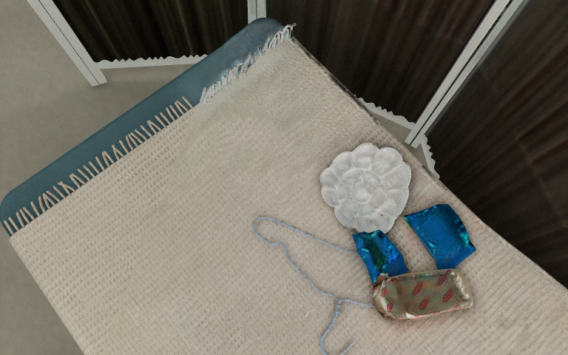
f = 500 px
### Compare the gold snack packet at x=412, y=302 with point x=269, y=83: which one is closer to the camera?
The gold snack packet at x=412, y=302.

### Estimate how far from the lens the white flower shaped tray at x=360, y=189 is.
Around 95.1 centimeters.

### Between point x=441, y=313 and point x=511, y=56, which is further from where the shot was taken?
Point x=511, y=56.

